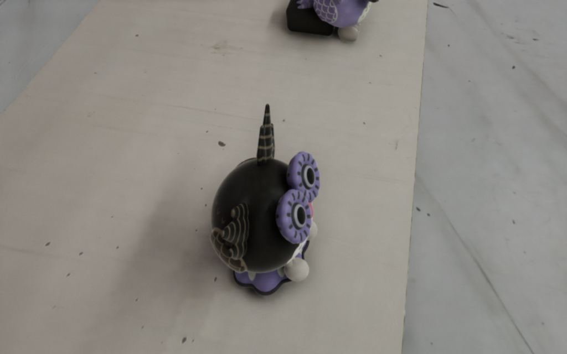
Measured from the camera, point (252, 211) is 13.5 centimeters away.
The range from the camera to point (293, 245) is 14.1 centimeters.
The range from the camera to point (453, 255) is 25.1 centimeters.
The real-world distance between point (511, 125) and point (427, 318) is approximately 15.4 centimeters.
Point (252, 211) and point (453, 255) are 15.6 centimeters apart.
